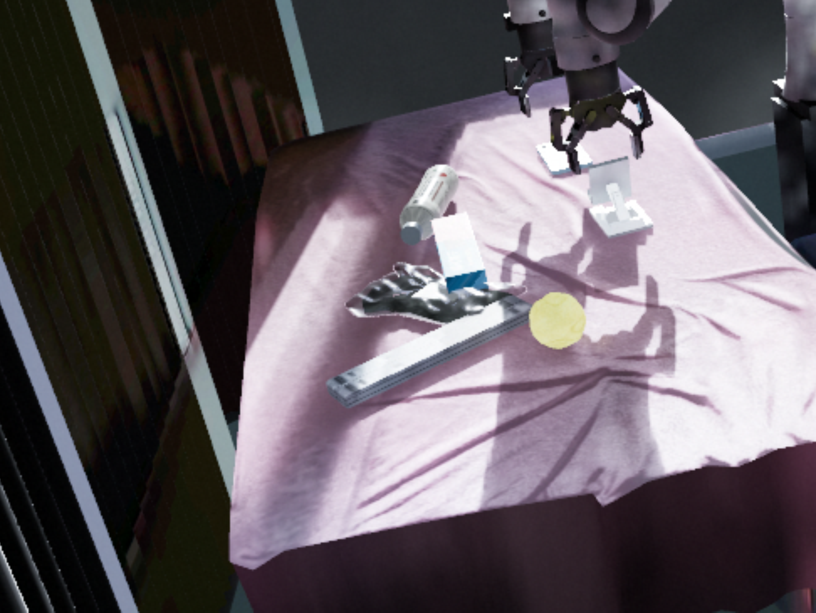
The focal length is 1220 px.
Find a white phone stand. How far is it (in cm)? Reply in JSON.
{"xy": [630, 215], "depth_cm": 180.3}
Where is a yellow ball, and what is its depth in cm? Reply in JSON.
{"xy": [554, 324], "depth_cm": 147.0}
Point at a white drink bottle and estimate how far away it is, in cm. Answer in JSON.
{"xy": [427, 210], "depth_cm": 189.1}
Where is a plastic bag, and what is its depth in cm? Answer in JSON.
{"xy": [402, 298], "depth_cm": 168.4}
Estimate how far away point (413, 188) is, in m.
2.139
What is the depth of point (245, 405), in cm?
155.9
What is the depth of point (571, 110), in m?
1.754
